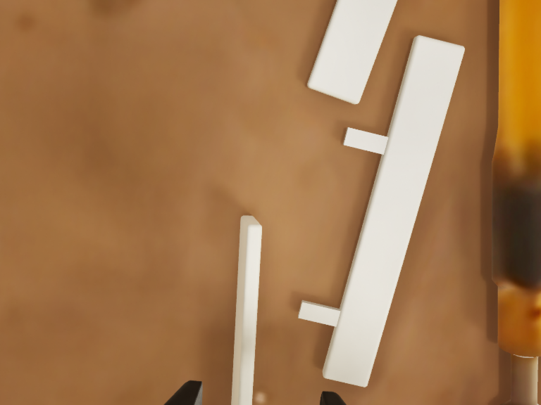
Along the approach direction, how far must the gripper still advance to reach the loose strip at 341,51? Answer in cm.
Around 4.1 cm
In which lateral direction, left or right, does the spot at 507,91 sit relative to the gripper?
Right
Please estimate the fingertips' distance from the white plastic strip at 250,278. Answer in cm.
Around 2.8 cm
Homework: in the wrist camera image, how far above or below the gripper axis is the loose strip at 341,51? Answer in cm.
6.6 cm up
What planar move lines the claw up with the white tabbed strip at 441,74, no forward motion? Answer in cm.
4.0 cm right, 6.1 cm up
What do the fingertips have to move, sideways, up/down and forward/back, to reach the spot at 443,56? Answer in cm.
4.0 cm right, 6.5 cm up, 4.2 cm forward
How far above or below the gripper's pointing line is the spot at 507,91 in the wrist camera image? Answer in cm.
5.8 cm up
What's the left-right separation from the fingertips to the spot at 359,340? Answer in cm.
2.4 cm right
